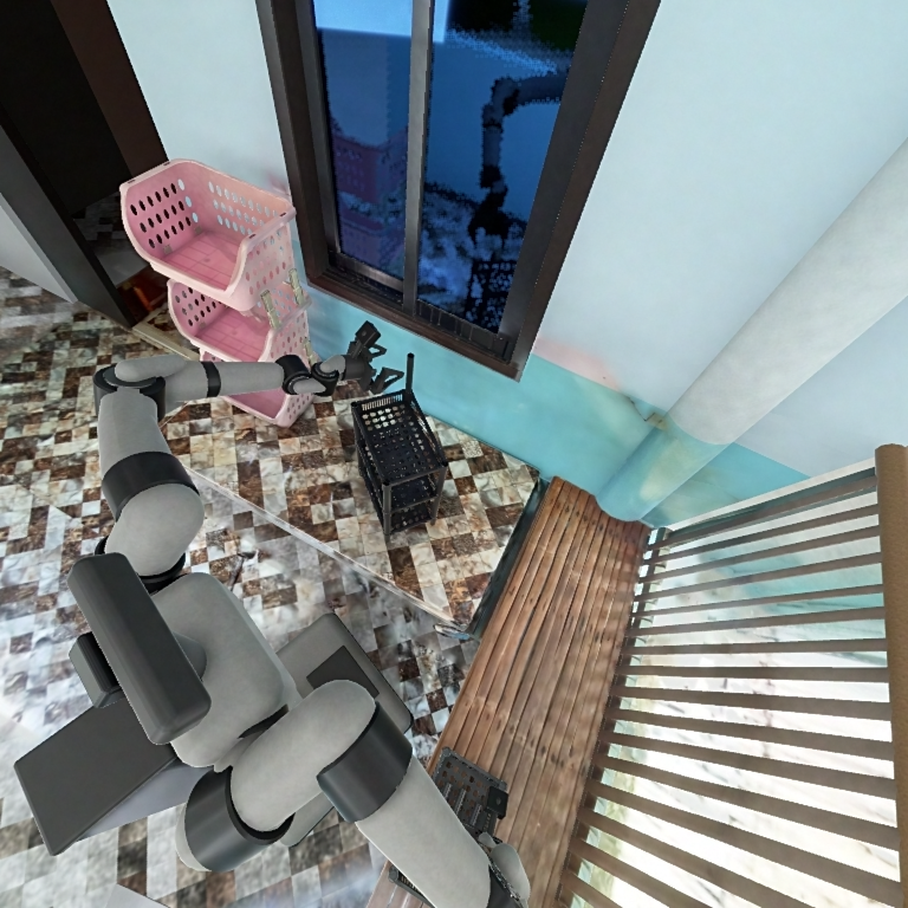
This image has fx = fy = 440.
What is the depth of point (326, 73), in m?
0.95
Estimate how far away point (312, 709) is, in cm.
43.3
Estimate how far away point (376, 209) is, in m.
1.15
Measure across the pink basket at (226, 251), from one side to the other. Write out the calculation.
Physical span ≈ 28.1 cm
Edge pixels: (180, 282), (231, 175)
Span in the image = √((231 - 180)² + (282 - 175)²) = 119 px
